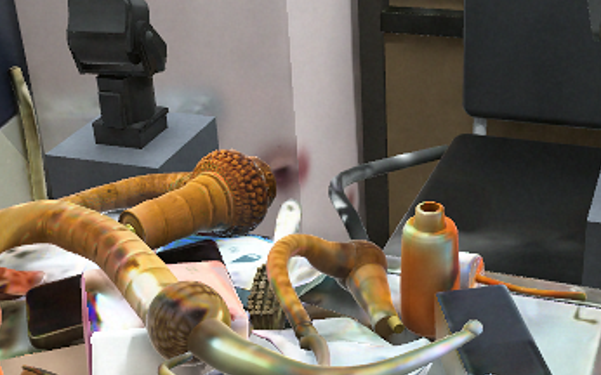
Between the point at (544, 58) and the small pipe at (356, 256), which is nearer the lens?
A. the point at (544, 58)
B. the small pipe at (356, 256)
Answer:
B. the small pipe at (356, 256)
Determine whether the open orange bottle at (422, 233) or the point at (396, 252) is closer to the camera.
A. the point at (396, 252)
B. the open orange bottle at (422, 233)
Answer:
B. the open orange bottle at (422, 233)
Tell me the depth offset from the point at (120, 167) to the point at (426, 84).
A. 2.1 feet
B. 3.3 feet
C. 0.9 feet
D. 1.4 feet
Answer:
A. 2.1 feet
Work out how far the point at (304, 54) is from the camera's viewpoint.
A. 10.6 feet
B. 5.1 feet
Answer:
B. 5.1 feet
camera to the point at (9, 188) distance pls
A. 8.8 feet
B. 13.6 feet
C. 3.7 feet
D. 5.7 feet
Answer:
D. 5.7 feet
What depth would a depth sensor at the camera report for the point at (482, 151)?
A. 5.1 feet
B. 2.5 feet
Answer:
A. 5.1 feet
